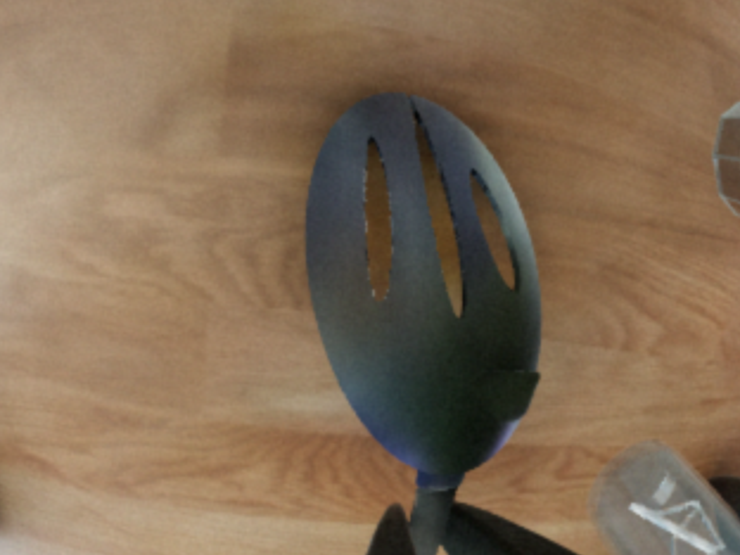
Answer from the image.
### From point column 328, row 252, how far is the black slotted spoon at column 399, row 359? No need to be exact.
about 3 cm

### Depth to the black slotted spoon at column 399, row 359, please. No need to be exact.
about 10 cm

### Tell me how far it is between point column 511, row 364 and point column 380, row 145. No need to be exact.
about 6 cm

### Measure the straight-line distance from point column 466, row 525 to point column 420, row 117. No need to be exact.
about 12 cm

### How far apart are point column 416, row 181 and point column 347, row 167 in real space, point to point? No need to be exact.
about 2 cm

### distance from camera to point column 347, row 167? No need to be exact.
about 12 cm

### What's the camera depth reading for point column 420, row 117? No need to be exact.
about 13 cm

